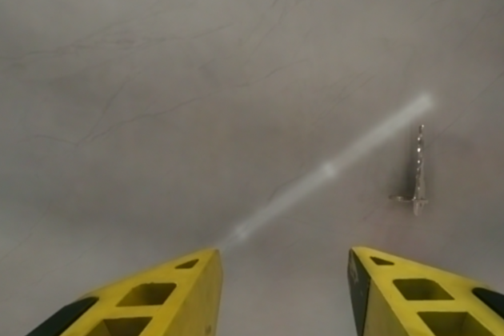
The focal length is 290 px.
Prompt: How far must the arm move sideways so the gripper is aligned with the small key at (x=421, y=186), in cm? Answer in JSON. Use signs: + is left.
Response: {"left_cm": -7}

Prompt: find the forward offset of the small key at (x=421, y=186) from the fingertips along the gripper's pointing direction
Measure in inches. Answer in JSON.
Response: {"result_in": 2}

